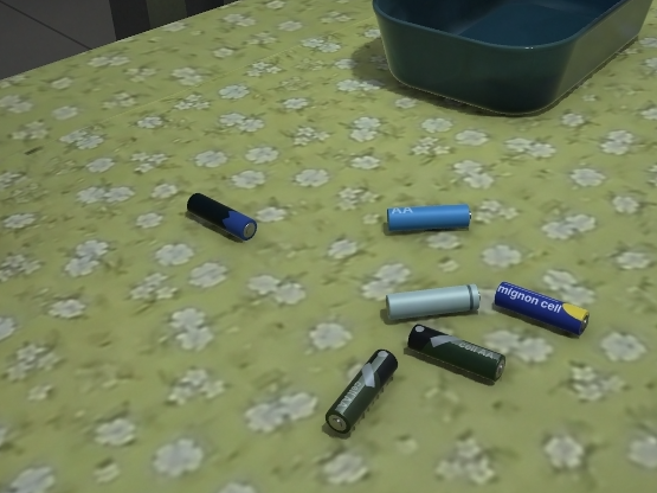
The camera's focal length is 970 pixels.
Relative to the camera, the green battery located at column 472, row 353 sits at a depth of 47.7 cm.
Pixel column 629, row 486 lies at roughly 42.1 cm from the camera.
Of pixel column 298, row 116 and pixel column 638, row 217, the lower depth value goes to pixel column 638, row 217.
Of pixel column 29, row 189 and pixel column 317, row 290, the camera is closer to pixel column 317, row 290.
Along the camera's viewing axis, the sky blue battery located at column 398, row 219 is 58.2 cm out.
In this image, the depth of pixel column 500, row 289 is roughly 51.9 cm.
